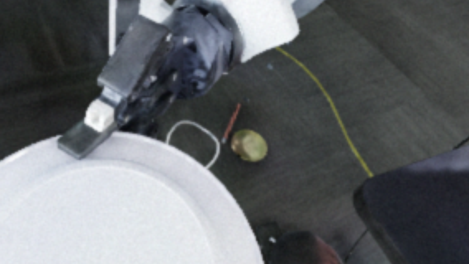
Grasp planning: width of the small olive-green disc?
(1) 13 centimetres
(2) 9 centimetres
(3) 6 centimetres
-> 1
How much distance separates the camera from the small olive-green disc?
(1) 197 centimetres
(2) 130 centimetres
(3) 449 centimetres
(4) 297 centimetres
-> 2
